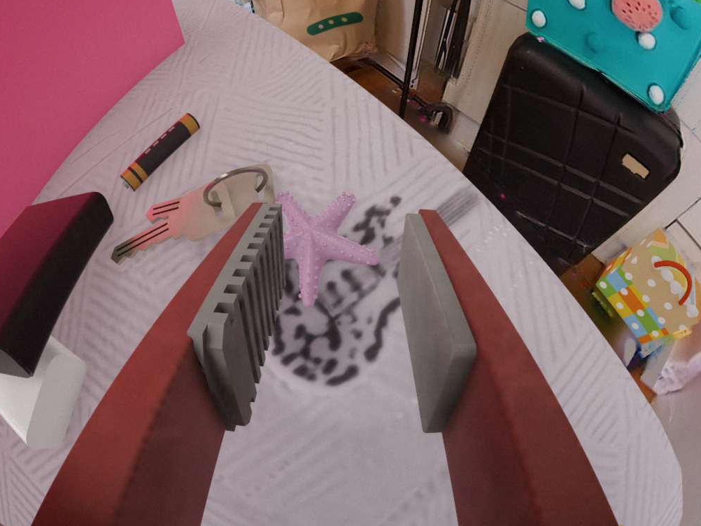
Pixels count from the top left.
With the purple starfish at (308,251) as zero, what's the depth of pixel (594,126) in cm? Format: JSON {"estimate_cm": 30.0}
Would the black power bank at (32,274) be more than 5.5 centimetres from the camera in this shot? Format: JSON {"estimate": true}
how far between the black power bank at (32,274) and the gift box at (655,267)
Answer in cm. Format: JSON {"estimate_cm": 90.5}
Depth reading at the gift box at (655,267) in cm? Format: JSON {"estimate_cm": 54.9}
